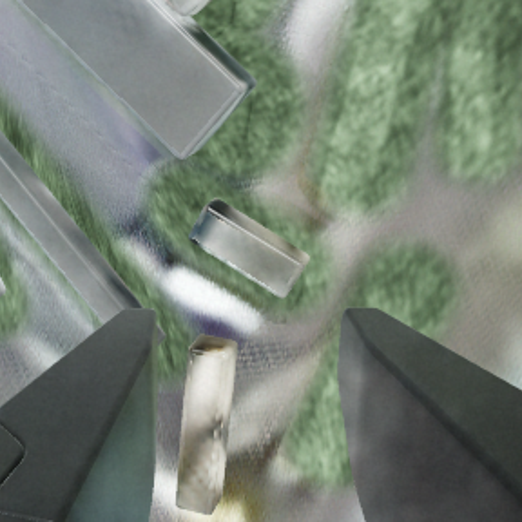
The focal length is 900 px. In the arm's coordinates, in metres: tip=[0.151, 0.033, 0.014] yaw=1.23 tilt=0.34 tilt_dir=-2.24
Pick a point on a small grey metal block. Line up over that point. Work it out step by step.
Small grey metal block: at (222, 231)
Going straight down, the gripper lands at: (338, 209)
Error right in the picture ≈ -0.022 m
Error up in the picture ≈ -0.005 m
Picture right, in the arm's axes = (cos(yaw), sin(yaw)) = (cos(1.23), sin(1.23)) = (0.334, 0.942)
Picture up, in the arm's axes = (-sin(yaw), cos(yaw)) = (-0.942, 0.334)
Move = error right · picture right + error up · picture up = -0.022 · (0.334, 0.942) + (-0.005) · (-0.942, 0.334) = (-0.003, -0.022) m
New position = tip + move = (0.151, 0.033) + (-0.003, -0.022) = (0.148, 0.011) m
Length of the move = √((-0.003)² + (-0.022)²) = 0.022 m
Lined up before moving (within 0.02 m)? 0.022 ≥ 0.02, so no
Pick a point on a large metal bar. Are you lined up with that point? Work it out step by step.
Large metal bar: at (131, 44)
Going straight down, the gripper lands at: (338, 209)
Error right in the picture ≈ -0.039 m
Error up in the picture ≈ 0.032 m
Picture right, in the arm's axes = (cos(yaw), sin(yaw)) = (cos(1.23), sin(1.23)) = (0.334, 0.942)
Picture up, in the arm's axes = (-sin(yaw), cos(yaw)) = (-0.942, 0.334)
Move = error right · picture right + error up · picture up = -0.039 · (0.334, 0.942) + 0.032 · (-0.942, 0.334) = (-0.043, -0.026) m
New position = tip + move = (0.151, 0.033) + (-0.043, -0.026) = (0.108, 0.007) m
Length of the move = √((-0.043)² + (-0.026)²) = 0.050 m
Lined up (within 0.02 m)? 0.050 ≥ 0.02, so no
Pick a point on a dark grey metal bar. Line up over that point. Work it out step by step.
Dark grey metal bar: at (86, 258)
Going straight down, the gripper lands at: (338, 209)
Error right in the picture ≈ -0.052 m
Error up in the picture ≈ -0.013 m
Picture right, in the arm's axes = (cos(yaw), sin(yaw)) = (cos(1.23), sin(1.23)) = (0.334, 0.942)
Picture up, in the arm's axes = (-sin(yaw), cos(yaw)) = (-0.942, 0.334)
Move = error right · picture right + error up · picture up = -0.052 · (0.334, 0.942) + (-0.013) · (-0.942, 0.334) = (-0.005, -0.053) m
New position = tip + move = (0.151, 0.033) + (-0.005, -0.053) = (0.146, -0.020) m
Length of the move = √((-0.005)² + (-0.053)²) = 0.053 m
Lined up before moving (within 0.02 m)? 0.053 ≥ 0.02, so no
